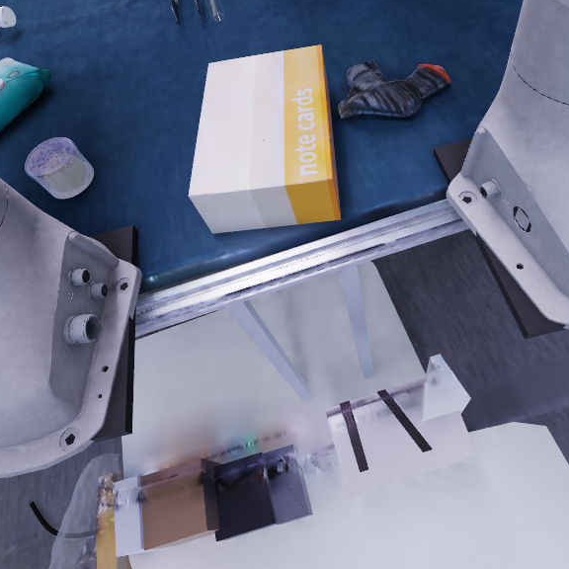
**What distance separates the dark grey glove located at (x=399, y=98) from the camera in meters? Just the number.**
0.468

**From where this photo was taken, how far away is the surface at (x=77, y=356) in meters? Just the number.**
0.400

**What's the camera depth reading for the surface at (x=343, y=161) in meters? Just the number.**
0.476

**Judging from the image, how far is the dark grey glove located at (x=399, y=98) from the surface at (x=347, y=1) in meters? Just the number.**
0.246

